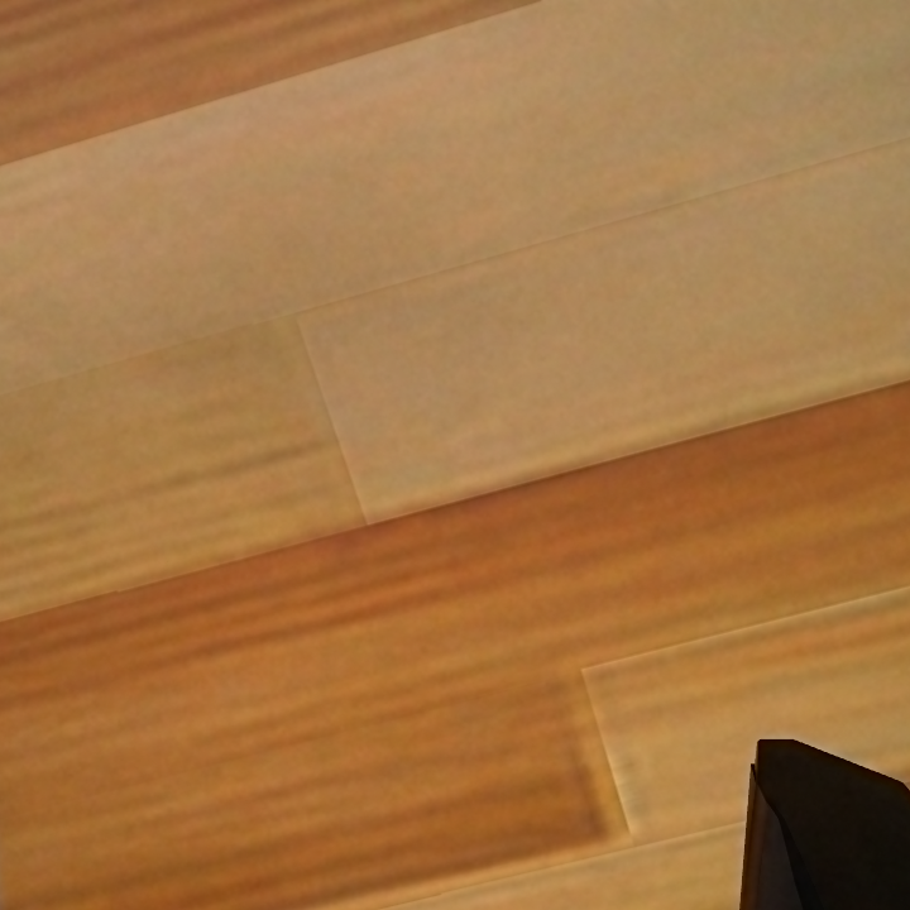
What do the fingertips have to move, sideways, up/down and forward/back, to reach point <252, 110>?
From the current fingertip position, point <252, 110> is reached by moving 12 millimetres left, 24 millimetres up and 111 millimetres forward.

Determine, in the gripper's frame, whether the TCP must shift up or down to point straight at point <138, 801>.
For pointing at point <138, 801>, the required vertical shift in the gripper frame is down.

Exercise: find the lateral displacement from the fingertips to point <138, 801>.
The sideways correction needed to align the end effector with point <138, 801> is 31 millimetres left.

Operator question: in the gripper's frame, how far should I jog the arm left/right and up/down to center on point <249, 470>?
To line the gripper up with point <249, 470> in its own frame, it should move 13 millimetres left and 24 millimetres down.

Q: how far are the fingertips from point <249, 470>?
Right now, point <249, 470> is 114 millimetres from the gripper tips.

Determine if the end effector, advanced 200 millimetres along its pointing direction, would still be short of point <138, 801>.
No

